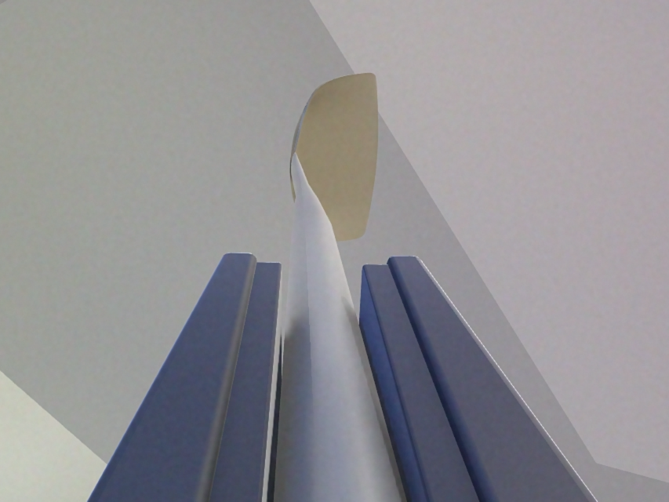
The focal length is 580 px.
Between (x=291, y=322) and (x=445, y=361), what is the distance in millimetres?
26

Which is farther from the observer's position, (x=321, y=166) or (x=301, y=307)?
(x=321, y=166)

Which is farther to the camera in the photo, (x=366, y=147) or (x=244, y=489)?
(x=366, y=147)

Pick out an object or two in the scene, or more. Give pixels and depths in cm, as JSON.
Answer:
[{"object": "steel spatula", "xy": [327, 449], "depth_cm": 3.8}]

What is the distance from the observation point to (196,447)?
0.04 meters

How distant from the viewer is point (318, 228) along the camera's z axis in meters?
0.11

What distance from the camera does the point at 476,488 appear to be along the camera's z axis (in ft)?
0.12

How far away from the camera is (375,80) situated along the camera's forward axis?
36.6 cm

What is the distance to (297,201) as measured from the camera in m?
0.16

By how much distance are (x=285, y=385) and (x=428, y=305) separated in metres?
0.02

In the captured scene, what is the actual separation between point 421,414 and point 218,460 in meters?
0.01

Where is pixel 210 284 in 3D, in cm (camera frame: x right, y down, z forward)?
(-1.3, 0.4, 6.1)

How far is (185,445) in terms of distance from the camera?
0.04 m

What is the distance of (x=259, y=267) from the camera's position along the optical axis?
0.07 meters

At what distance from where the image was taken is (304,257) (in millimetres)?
89

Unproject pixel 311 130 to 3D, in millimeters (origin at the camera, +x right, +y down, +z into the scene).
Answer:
(-13, -67, 324)

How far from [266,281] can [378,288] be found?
12 millimetres

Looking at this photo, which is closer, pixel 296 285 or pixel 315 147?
pixel 296 285
